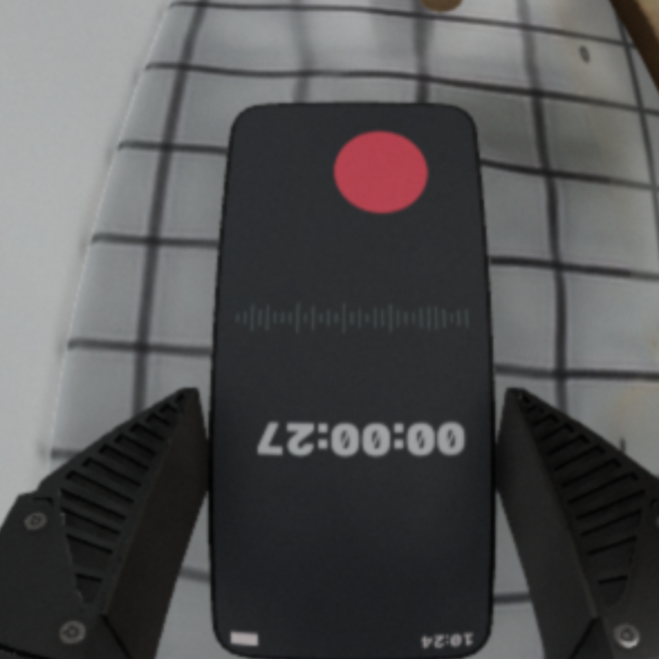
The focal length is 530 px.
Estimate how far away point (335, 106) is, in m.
0.15
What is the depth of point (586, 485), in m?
0.09
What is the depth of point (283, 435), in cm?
13.1
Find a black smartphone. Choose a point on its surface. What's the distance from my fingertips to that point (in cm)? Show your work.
Where the fingertips would meet: at (352, 412), depth ≈ 13.9 cm
Black smartphone: at (296, 518), depth ≈ 12.7 cm
Forward = object depth − fingertip depth = 12.7 − 13.9 = -1.2 cm
Right of the fingertips ≈ -1.4 cm
Down from the fingertips ≈ 2.6 cm
Distance = √(forward² + right² + down²) = √((-1.2)² + (-1.4)² + 2.6²) = 3.2 cm
